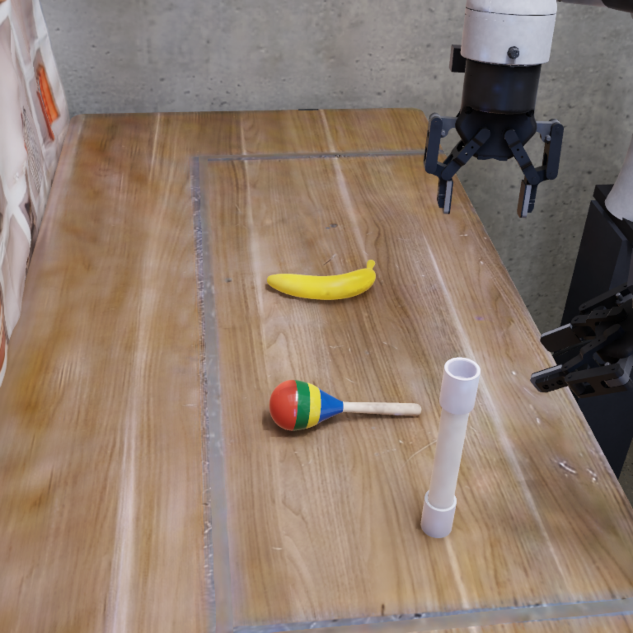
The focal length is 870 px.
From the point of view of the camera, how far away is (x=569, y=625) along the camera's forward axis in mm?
852

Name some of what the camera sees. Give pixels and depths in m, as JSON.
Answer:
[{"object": "white pipe", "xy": [439, 488], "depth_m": 0.895}, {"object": "yellow toy banana", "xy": [359, 280], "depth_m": 1.280}, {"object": "colorful maraca", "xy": [316, 407], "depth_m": 1.035}, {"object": "white cylinder", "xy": [455, 395], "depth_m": 0.815}]

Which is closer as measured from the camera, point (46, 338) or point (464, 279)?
point (46, 338)

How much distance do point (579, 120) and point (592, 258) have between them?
0.51 metres

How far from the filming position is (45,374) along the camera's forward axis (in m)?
1.13

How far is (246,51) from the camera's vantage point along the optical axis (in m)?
1.77

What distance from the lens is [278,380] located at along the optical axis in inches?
44.82

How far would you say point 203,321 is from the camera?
123.9cm

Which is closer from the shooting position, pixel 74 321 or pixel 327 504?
pixel 327 504

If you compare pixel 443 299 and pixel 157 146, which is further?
pixel 157 146

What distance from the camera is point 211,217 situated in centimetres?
147.8

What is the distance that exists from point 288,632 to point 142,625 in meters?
0.14

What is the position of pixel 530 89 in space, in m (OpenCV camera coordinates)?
(0.212, -0.225, 0.859)

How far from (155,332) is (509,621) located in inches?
24.26

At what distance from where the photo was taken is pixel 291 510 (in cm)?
96.0

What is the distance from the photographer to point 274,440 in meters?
1.05

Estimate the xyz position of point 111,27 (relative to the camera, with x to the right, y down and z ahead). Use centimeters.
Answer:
(-40.6, -57.2, 171.5)

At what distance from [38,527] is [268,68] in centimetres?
116.0
